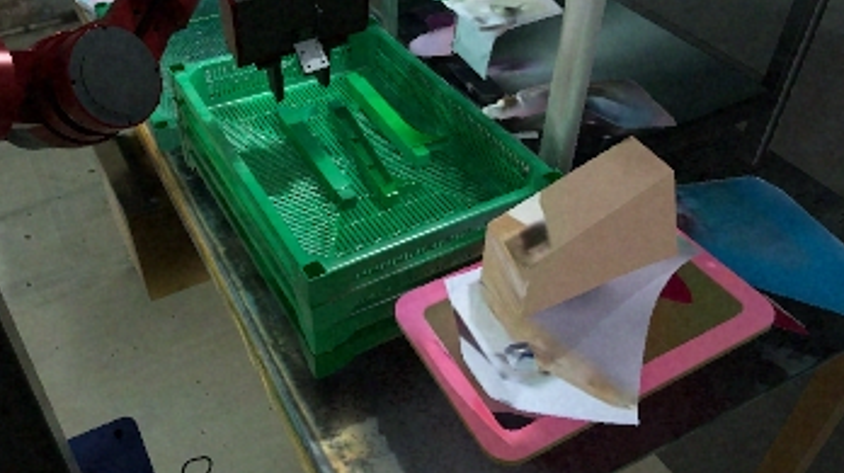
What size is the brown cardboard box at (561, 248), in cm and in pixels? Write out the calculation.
Actual size: about 19.6 cm
Endpoints: (490, 289), (673, 184)
Size in the image = sqrt((673 - 490)^2 + (289 - 184)^2) = 211 px
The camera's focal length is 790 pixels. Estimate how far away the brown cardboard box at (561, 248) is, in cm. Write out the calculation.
Depth = focal length * actual size / size in the image = 790 * 19.6 / 211 = 73.4 cm
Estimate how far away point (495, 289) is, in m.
0.723
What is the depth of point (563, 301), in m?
0.731
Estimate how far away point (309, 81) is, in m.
1.069
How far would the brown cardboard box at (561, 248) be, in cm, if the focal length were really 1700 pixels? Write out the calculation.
Depth = focal length * actual size / size in the image = 1700 * 19.6 / 211 = 157.9 cm
